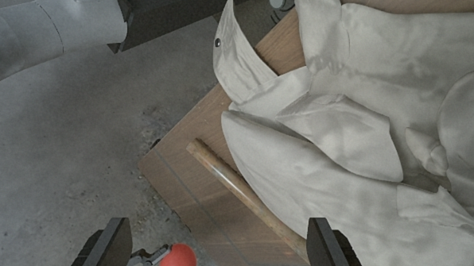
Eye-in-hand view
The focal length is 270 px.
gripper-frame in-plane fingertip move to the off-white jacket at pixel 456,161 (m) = right: 0.214, then down: 0.026
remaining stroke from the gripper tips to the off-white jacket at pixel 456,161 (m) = 0.111
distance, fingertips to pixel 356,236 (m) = 0.318
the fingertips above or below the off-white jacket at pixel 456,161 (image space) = below
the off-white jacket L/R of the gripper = right
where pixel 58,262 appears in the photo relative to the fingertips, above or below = below
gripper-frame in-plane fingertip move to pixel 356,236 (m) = right: 0.179, then down: 0.184
